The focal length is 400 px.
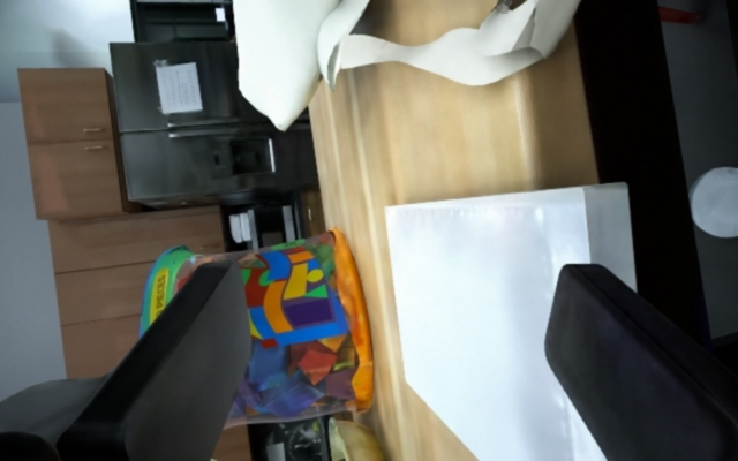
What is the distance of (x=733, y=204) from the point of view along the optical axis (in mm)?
989

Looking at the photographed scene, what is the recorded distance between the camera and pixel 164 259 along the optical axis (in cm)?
56.6

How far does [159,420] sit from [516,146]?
0.605 feet

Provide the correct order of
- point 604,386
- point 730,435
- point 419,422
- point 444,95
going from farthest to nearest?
1. point 419,422
2. point 444,95
3. point 604,386
4. point 730,435

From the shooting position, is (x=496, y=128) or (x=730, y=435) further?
(x=496, y=128)

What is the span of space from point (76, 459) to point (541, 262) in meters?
0.15

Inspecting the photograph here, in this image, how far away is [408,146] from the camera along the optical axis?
31.8 centimetres

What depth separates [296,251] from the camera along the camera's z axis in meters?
0.58

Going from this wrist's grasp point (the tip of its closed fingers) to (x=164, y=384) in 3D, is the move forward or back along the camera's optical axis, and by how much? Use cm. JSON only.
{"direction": "back", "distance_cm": 3.5}

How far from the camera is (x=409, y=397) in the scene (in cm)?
40.2

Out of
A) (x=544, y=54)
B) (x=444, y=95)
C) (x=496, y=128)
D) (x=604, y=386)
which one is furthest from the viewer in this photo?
(x=444, y=95)

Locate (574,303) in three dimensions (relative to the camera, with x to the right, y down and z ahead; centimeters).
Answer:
(3.5, 1.2, 6.9)

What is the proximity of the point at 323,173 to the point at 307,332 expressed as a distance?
0.976ft

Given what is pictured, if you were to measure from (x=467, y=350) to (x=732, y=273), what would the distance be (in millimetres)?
1166

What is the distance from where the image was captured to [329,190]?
26.41 inches

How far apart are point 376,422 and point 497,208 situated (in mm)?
476

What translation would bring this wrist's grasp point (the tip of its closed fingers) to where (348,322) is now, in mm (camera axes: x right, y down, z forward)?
(-32, 105, 436)

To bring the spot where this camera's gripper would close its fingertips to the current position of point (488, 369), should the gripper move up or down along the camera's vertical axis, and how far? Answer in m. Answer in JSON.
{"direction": "down", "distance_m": 0.059}

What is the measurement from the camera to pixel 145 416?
0.04 meters

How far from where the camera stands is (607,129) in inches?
8.46

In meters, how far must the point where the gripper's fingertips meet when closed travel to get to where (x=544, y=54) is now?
0.15

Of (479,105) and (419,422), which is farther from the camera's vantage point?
(419,422)

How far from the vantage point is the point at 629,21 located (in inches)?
8.78

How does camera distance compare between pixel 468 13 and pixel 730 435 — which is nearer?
pixel 730 435

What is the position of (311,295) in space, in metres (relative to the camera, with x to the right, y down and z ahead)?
(-0.075, 0.085, 0.528)

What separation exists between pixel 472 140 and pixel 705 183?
1148mm

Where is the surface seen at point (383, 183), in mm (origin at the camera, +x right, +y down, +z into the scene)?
(14, -45, 391)
